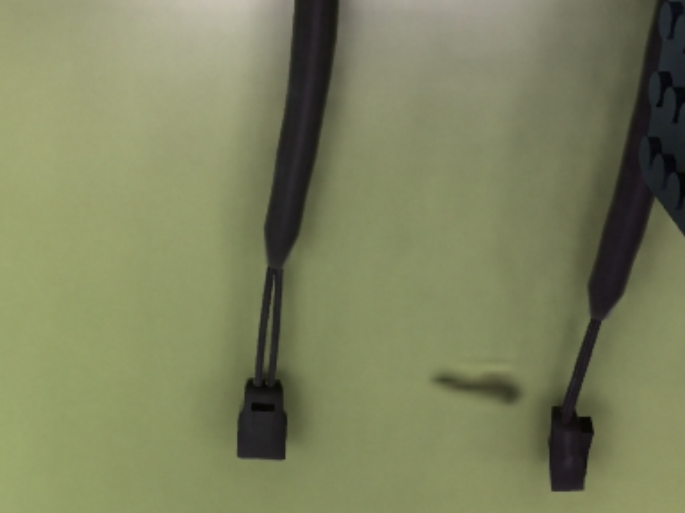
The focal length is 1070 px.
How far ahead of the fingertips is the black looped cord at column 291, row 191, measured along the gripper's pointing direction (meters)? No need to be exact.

Roughly 0.05 meters ahead of the tips.

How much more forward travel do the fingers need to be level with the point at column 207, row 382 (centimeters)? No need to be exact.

About 6 centimeters, forward only.

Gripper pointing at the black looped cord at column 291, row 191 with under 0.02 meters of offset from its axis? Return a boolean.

False

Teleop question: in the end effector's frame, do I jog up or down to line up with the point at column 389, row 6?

You'd move down.

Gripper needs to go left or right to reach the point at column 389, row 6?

right

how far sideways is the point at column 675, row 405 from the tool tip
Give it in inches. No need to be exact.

Should be 3 inches right.

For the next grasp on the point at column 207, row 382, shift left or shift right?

Left, I think.

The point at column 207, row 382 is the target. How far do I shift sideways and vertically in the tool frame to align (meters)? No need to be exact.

It's 0.01 meters left and 0.08 meters down.

